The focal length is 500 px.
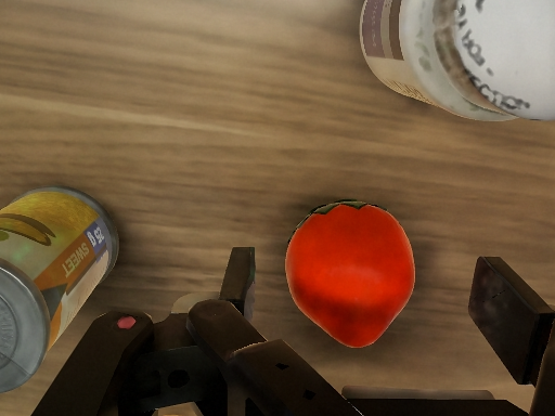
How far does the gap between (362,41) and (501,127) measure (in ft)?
0.201

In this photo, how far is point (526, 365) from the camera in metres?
0.130

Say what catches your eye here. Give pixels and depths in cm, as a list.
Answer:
- red toy (368, 281): 15.0 cm

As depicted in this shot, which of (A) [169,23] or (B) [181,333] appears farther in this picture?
(A) [169,23]

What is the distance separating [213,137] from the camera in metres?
0.179

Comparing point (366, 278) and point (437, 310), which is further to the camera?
point (437, 310)

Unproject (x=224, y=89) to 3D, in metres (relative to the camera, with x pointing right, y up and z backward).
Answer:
(-0.018, 0.042, -0.174)

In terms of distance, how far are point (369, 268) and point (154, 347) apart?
2.71 inches

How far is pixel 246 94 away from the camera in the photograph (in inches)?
6.87

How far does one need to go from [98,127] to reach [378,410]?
13.6 cm

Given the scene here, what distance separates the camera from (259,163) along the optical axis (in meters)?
0.182

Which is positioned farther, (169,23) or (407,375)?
(407,375)

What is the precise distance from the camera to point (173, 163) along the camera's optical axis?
182 mm

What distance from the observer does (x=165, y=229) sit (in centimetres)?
19.0

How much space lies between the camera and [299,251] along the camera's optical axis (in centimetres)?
16.1

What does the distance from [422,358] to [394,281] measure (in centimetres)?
7.6

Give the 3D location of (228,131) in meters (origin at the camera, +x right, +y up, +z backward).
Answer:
(-0.018, 0.027, -0.178)

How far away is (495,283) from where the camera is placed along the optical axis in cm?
14.5
